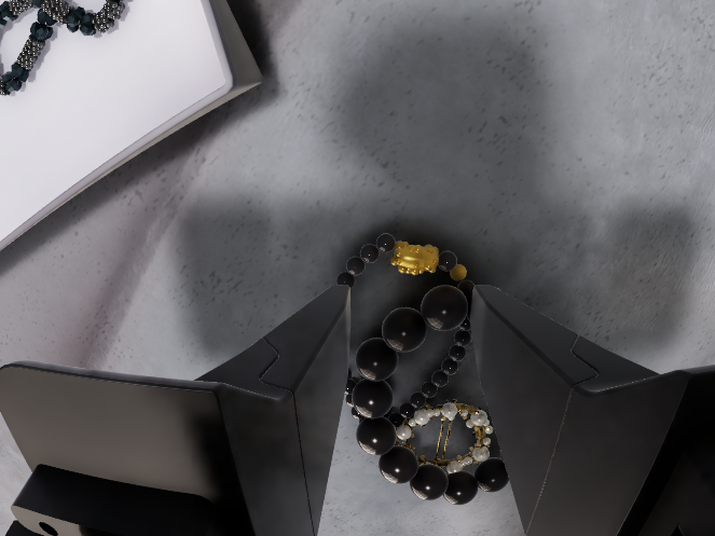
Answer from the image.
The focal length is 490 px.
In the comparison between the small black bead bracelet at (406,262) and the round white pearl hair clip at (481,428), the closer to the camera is the small black bead bracelet.
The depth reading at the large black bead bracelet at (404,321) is 0.161m.
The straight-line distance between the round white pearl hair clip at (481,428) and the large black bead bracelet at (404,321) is 0.062m.
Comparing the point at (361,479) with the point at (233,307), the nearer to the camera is the point at (233,307).
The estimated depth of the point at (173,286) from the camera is 0.174m.
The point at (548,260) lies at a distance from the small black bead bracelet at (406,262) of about 0.052m.
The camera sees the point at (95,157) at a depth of 0.153m.
